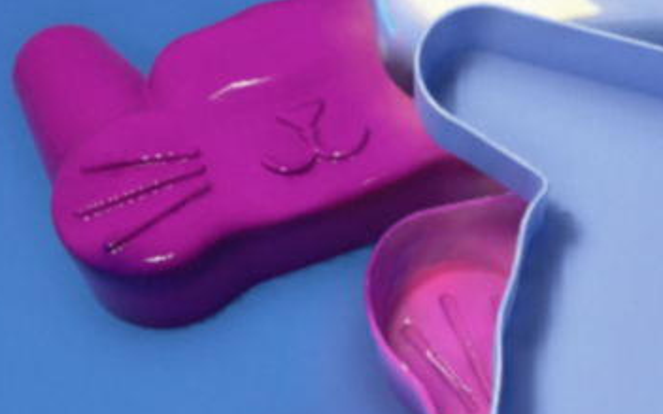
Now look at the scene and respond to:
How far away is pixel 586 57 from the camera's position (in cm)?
24.0

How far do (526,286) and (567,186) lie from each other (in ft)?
0.08

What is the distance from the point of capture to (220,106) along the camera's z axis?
28.0cm

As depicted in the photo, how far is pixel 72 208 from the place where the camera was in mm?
268

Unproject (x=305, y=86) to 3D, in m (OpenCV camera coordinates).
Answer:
(-0.006, -0.027, 0.282)

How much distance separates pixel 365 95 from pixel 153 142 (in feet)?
0.16

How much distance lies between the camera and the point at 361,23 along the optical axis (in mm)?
286

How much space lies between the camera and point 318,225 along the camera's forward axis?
27.3cm

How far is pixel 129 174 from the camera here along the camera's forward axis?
273mm

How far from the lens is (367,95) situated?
0.915 feet

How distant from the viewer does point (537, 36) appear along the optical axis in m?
0.24

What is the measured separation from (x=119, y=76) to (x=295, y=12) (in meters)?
0.04

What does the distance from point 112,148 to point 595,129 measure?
10.6 cm

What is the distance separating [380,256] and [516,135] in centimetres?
3.7

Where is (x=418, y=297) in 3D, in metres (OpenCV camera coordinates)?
(0.019, 0.020, 0.273)

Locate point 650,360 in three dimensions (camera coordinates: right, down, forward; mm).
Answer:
(60, 29, 228)

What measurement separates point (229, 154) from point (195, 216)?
0.02 meters

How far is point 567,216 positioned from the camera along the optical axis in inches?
9.40
